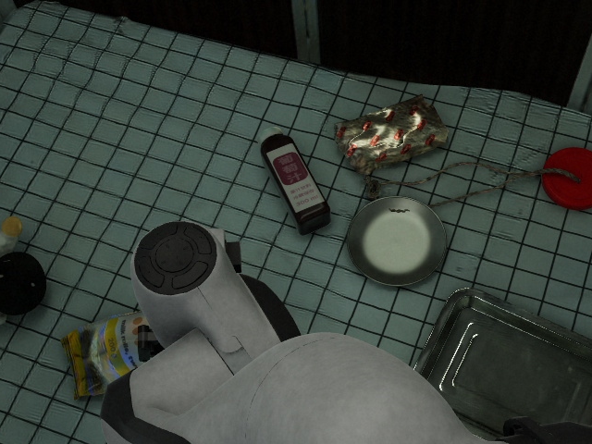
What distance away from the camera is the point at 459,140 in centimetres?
133.0

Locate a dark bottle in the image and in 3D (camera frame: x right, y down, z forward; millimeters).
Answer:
(295, 169), at (-1, -71, 1275)

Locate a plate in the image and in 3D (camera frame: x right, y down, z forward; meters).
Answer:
[422, 237], at (0.172, 0.021, 1.269)

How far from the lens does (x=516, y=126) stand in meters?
1.332

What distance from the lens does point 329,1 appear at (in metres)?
1.508

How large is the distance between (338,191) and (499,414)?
0.375m

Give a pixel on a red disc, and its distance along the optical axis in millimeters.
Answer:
(564,184), 1273 millimeters

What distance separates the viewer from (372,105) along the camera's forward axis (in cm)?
136.8

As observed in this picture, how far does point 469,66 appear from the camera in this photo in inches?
56.60

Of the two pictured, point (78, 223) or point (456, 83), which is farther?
point (456, 83)

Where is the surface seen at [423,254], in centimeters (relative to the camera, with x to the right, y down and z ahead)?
(17.1, 4.4, 125.8)

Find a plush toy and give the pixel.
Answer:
[6,283]

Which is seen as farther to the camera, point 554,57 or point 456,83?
point 456,83

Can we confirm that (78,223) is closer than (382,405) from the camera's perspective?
No

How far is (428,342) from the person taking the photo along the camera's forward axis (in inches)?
46.61

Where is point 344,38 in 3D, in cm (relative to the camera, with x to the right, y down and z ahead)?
(8.2, -30.9, 157.2)

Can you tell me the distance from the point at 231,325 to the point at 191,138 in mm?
642

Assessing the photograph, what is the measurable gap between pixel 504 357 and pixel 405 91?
16.71 inches

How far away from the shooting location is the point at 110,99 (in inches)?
55.28

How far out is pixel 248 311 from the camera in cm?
77.4

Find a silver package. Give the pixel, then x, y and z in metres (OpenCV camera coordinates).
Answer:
(376,149), at (0.111, -0.101, 1.299)

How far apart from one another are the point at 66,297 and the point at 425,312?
0.481m
